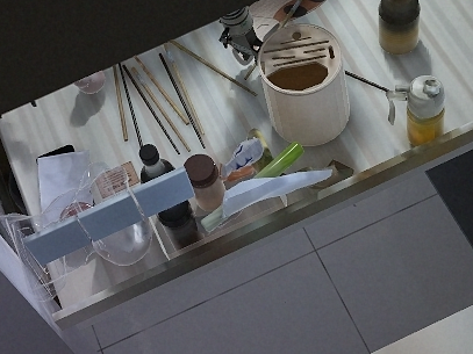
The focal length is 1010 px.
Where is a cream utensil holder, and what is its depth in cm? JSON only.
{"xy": [316, 66], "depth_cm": 184.0}
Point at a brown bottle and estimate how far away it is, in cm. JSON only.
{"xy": [399, 30], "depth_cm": 192.4}
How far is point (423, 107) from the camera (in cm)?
175.2
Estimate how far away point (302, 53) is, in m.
1.800
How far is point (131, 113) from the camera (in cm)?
202.4
